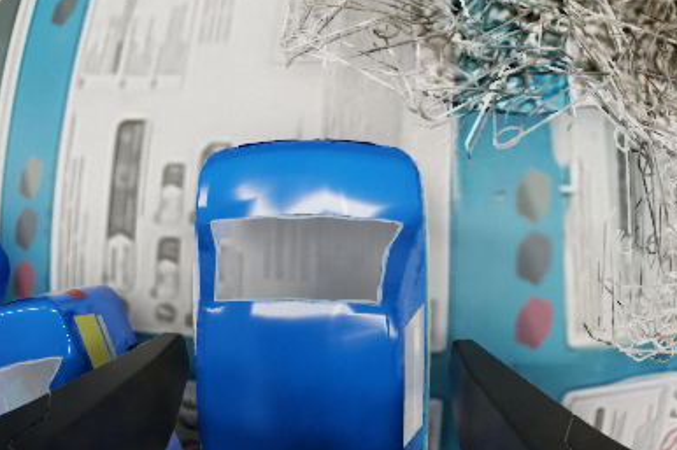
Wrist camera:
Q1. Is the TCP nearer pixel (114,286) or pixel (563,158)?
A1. Pixel (114,286)

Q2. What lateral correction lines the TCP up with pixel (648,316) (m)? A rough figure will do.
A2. 0.09 meters right

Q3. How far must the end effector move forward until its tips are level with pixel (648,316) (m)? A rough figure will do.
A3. About 0.01 meters

